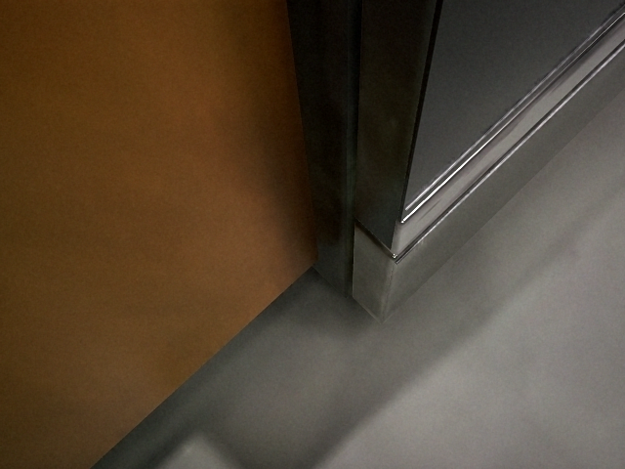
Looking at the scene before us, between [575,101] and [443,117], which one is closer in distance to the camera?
[443,117]

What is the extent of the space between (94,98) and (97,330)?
0.189 metres

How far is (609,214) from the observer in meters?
0.800

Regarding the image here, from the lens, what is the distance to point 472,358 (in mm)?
748

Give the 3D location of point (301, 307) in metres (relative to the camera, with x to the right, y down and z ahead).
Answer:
(-0.012, 0.079, 0.778)

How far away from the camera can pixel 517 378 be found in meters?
0.738

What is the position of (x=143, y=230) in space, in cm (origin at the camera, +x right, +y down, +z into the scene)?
(-9.1, -0.2, 38.7)

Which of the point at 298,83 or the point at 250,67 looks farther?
the point at 298,83

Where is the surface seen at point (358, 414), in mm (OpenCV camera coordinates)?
(47, 183, 733)

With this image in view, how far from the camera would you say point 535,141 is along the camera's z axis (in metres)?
0.604

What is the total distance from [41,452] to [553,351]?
50.3 cm

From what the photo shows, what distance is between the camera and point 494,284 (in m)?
0.776

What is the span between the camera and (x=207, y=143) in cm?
37.3

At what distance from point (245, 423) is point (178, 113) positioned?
0.472 m

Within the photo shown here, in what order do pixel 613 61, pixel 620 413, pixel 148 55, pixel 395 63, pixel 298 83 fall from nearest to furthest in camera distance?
1. pixel 148 55
2. pixel 395 63
3. pixel 298 83
4. pixel 613 61
5. pixel 620 413

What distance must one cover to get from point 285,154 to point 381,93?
115 millimetres

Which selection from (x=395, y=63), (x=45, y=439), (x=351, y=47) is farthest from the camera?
(x=45, y=439)

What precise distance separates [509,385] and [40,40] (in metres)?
0.613

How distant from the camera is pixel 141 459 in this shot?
0.727m

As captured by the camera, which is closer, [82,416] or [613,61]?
[82,416]

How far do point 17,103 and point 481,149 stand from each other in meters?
0.306

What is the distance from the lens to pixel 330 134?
1.448 ft

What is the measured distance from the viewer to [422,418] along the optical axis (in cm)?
72.8
